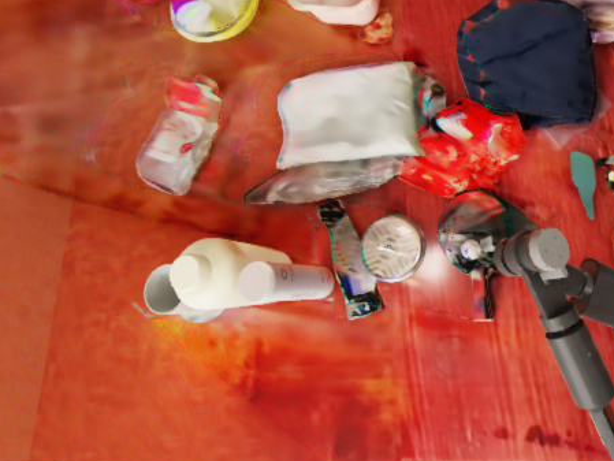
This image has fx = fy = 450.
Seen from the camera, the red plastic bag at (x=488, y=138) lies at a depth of 80.4cm.
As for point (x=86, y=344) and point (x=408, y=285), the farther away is point (x=86, y=344).
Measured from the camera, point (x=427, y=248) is 91.9cm away.
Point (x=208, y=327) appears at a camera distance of 114.5cm.
